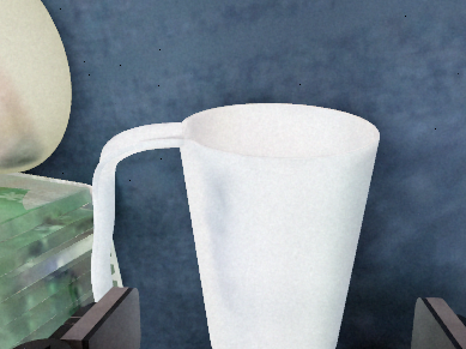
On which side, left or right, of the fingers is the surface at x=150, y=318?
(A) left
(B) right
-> A
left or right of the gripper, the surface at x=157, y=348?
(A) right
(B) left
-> B
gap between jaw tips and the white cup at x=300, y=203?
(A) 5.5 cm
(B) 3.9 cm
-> B
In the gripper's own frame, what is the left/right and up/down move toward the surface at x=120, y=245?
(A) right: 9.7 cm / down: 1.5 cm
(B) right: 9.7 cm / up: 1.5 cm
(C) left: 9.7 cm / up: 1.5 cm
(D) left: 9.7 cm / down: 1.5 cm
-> D
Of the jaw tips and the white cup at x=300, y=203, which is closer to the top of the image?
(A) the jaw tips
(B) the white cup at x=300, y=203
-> B
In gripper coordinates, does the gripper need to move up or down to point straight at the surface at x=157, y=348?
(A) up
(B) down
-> B
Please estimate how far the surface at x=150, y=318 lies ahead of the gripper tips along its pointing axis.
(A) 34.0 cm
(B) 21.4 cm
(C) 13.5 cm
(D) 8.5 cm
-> C
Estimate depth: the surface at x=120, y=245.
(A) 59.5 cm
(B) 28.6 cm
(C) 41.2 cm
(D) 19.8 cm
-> B
